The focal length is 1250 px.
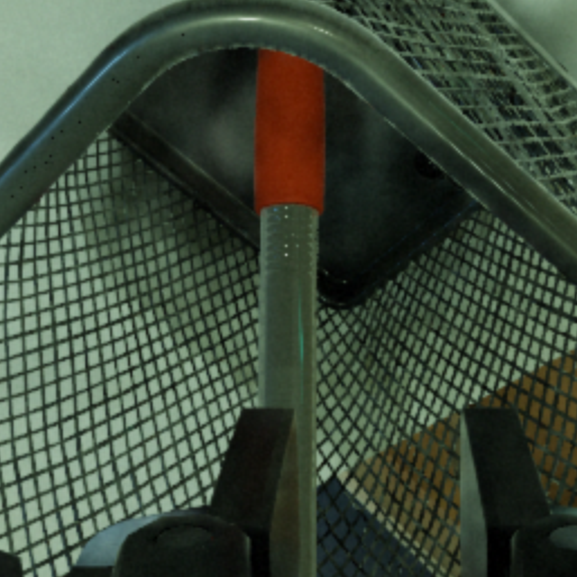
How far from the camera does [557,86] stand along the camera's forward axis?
0.719 feet

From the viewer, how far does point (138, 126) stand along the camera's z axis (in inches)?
9.66

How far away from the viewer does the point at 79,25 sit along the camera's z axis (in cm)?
23.8

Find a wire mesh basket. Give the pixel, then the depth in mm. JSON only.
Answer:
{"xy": [185, 88], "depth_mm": 241}

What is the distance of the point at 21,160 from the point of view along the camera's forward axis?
0.13 meters

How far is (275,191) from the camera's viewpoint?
19.8cm
